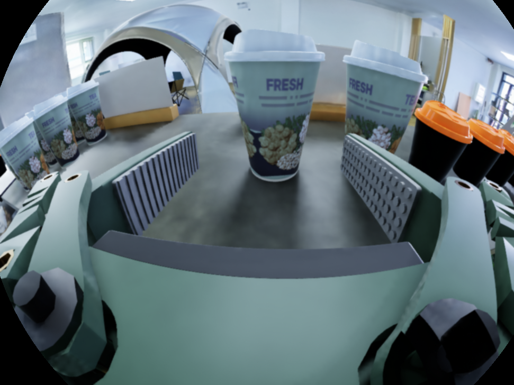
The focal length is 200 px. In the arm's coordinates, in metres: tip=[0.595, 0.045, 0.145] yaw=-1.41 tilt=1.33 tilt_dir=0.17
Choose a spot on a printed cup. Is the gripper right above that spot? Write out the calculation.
Printed cup: at (276, 110)
Spot straight below the gripper: (270, 225)
Gap right in the image ≈ 0.004 m
Gap up in the image ≈ 0.050 m
Image right, in the arm's axes = (cos(yaw), sin(yaw)) = (cos(-1.41), sin(-1.41)) = (0.160, -0.987)
Image up, in the arm's axes = (-sin(yaw), cos(yaw)) = (0.987, 0.160)
Move = gap right * image right + gap up * image up = 0.004 * (0.160, -0.987) + 0.050 * (0.987, 0.160) = (0.050, 0.004) m
New position = tip + move = (0.595, 0.045) + (0.050, 0.004) = (0.645, 0.049) m
Distance to move = sqrt(0.050^2 + 0.004^2) = 0.050 m
Lined up (within 0.02 m)? 0.050 >= 0.02, so no
